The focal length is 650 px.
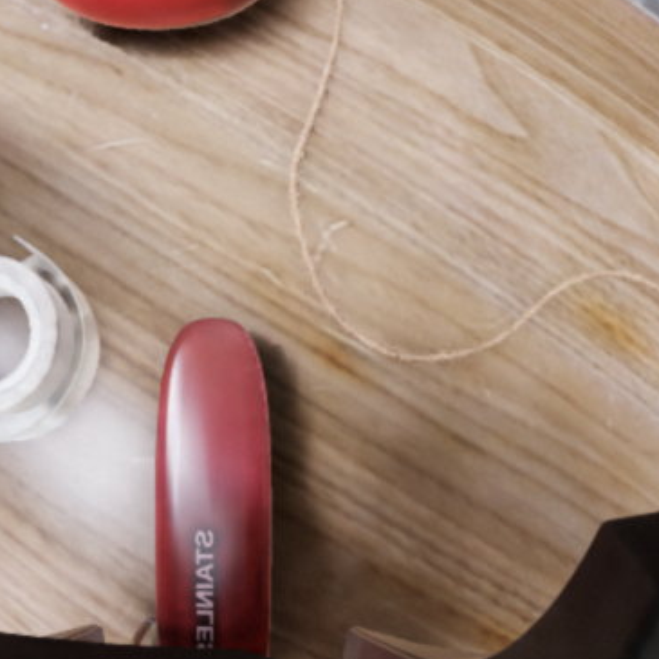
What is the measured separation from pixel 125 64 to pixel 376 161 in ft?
0.291

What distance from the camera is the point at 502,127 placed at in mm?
210

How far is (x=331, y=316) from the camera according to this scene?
19.2 cm

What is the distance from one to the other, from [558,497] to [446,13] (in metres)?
0.168

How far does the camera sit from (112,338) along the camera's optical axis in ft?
0.595

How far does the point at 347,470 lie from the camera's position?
186 millimetres

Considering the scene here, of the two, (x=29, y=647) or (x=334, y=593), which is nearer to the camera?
(x=29, y=647)

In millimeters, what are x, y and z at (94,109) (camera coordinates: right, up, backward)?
(-74, 71, -191)

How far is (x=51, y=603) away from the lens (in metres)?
0.167

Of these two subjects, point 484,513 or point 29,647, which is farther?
point 484,513

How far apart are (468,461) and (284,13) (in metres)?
0.158

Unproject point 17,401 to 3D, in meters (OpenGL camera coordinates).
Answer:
(-0.081, -0.020, -0.156)

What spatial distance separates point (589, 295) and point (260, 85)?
12.8 centimetres

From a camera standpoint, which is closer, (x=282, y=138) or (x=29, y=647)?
(x=29, y=647)

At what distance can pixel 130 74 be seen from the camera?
19.4 centimetres

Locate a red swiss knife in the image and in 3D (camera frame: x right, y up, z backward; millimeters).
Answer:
[203,567], at (-29, -58, -147)

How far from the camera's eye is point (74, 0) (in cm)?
16.2

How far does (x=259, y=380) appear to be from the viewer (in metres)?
0.156
